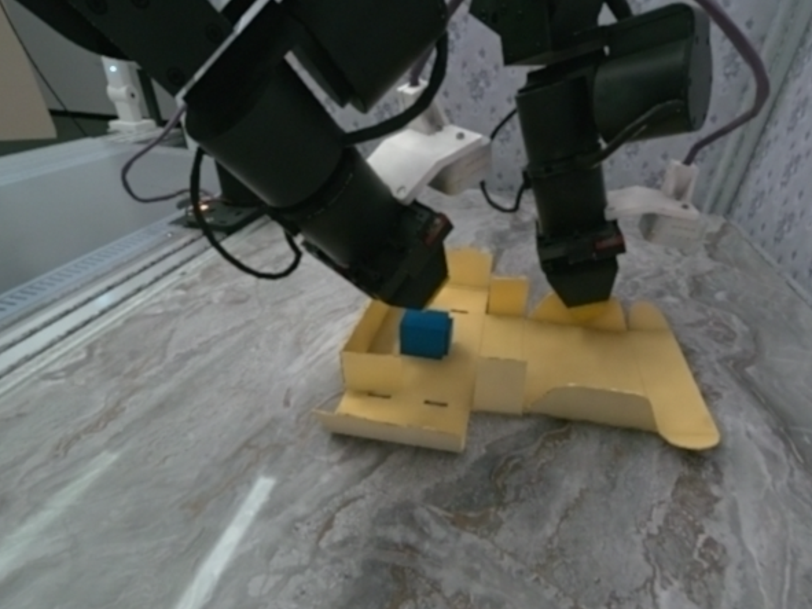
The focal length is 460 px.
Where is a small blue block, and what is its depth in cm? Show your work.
Location: (426, 326)
Edge pixels: (398, 334), (453, 334)
Size in pixels = 453 - 398 = 55 px
Actual size: about 4.7 cm
Depth = focal length * actual size / size in pixels = 460 * 4.7 / 55 = 39.3 cm
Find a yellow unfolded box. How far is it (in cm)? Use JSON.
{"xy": [601, 385], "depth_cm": 38.0}
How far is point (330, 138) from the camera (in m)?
0.226
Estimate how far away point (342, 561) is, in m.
0.249
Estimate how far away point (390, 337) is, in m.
0.424
